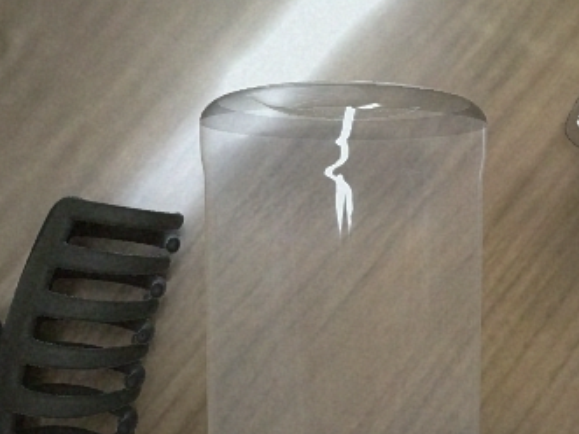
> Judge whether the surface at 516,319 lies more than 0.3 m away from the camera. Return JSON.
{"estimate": false}
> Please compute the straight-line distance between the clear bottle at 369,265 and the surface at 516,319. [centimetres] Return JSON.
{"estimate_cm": 9.6}
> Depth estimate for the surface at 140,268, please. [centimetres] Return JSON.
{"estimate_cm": 17.6}
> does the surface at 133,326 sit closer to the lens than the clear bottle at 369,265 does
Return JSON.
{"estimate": false}
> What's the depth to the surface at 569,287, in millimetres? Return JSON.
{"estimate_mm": 206}
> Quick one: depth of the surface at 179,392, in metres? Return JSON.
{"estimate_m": 0.203}
